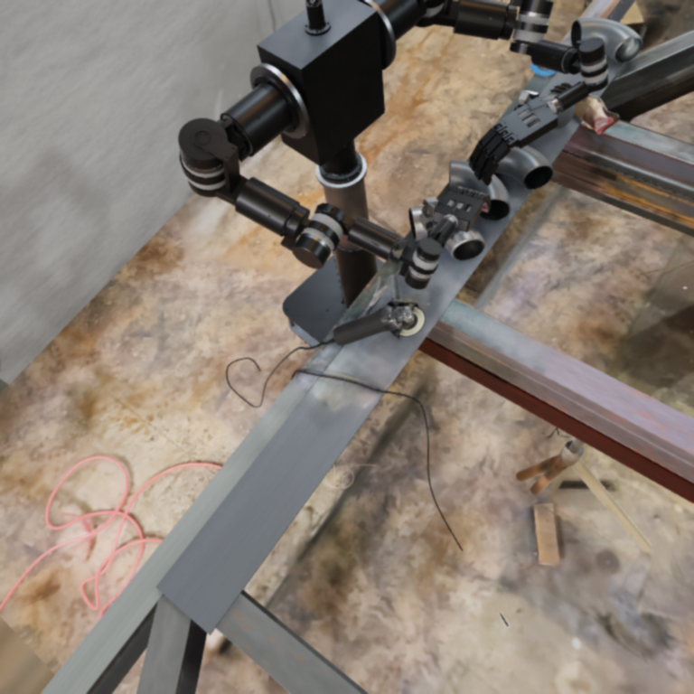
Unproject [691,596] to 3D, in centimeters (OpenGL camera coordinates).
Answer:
(143.6, -104.1, -249.0)

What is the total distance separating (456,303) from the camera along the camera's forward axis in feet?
6.207

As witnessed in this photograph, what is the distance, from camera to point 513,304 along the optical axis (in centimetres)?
324.7

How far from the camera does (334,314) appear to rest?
9.406 feet

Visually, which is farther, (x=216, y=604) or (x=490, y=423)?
(x=490, y=423)

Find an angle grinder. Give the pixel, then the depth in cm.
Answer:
(400,314), 178.0 cm

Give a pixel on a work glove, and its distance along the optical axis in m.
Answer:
[601,117], 2.158 m

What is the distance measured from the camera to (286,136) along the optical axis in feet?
6.075

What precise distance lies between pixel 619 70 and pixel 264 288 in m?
2.071

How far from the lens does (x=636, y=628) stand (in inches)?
96.82

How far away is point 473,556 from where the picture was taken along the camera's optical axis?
2662mm

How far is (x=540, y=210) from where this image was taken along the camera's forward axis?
3.533 m

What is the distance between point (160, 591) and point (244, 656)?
4.017ft

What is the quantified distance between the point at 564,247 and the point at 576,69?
5.646 ft

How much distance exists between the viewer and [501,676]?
243.3 centimetres

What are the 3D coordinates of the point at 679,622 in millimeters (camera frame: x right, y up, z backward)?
(1362, -1129, -2453)

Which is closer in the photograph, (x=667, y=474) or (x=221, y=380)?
(x=667, y=474)

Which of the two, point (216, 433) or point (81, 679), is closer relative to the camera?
point (81, 679)

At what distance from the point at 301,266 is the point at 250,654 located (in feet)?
7.883
